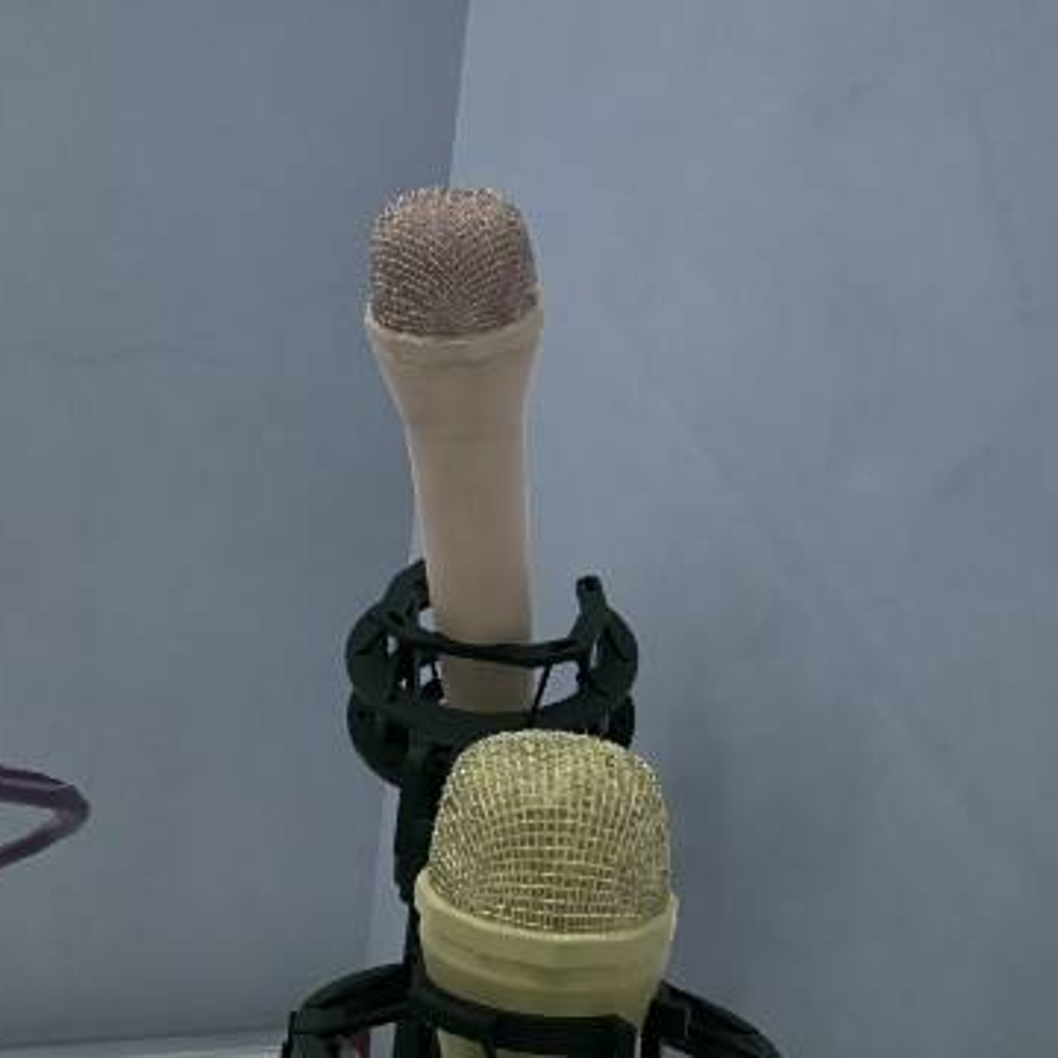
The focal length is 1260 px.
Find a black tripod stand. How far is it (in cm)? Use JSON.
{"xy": [380, 997], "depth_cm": 27.8}
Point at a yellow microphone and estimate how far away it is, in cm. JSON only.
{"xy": [562, 824], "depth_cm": 22.7}
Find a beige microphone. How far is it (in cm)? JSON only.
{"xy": [436, 298], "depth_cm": 33.8}
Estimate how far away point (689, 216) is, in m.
0.509
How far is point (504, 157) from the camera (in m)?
0.695
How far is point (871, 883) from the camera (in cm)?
38.0
